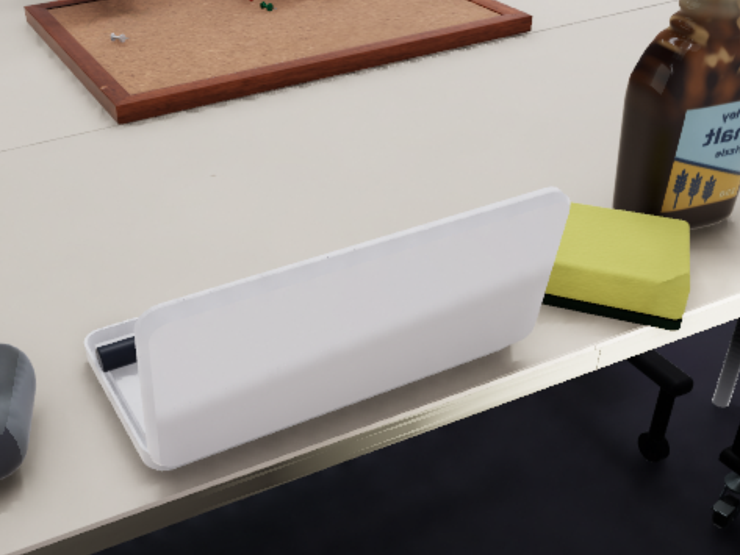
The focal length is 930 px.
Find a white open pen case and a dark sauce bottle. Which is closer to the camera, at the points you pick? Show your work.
White open pen case: pixel (185, 377), depth ≈ 36.4 cm
Dark sauce bottle: pixel (693, 61), depth ≈ 49.3 cm
Depths: 36.4 < 49.3
Closer to the camera: white open pen case
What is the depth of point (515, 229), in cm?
39.8
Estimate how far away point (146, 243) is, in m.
0.580
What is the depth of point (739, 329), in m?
1.484
